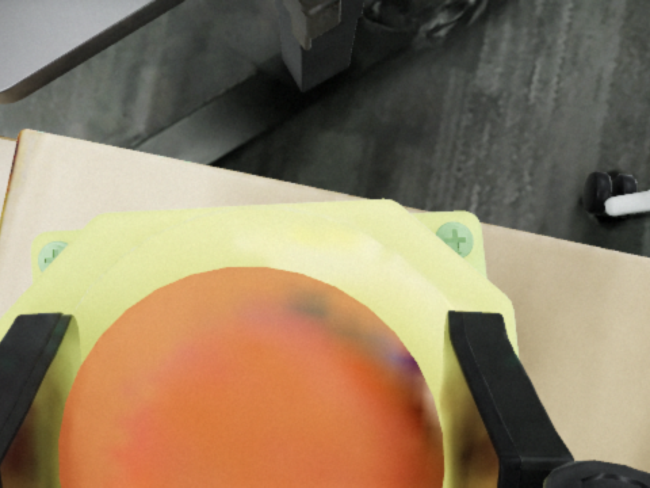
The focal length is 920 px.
Q1. Give me the depth of pixel [190, 445].
A1. 9.8 centimeters

Q2. So how far away from us is pixel [230, 347] in this picture?
A2. 9.9 centimeters

Q3. From where the camera sits, does pixel [83, 384] lie nearer than pixel [570, 387]? True or false?
A3. true

Q4. What's the range from the camera to pixel [604, 480]?
A4. 7.7 centimeters

Q5. Is pixel [41, 167] more remote from the camera than pixel [344, 419]? True or false?
A5. true

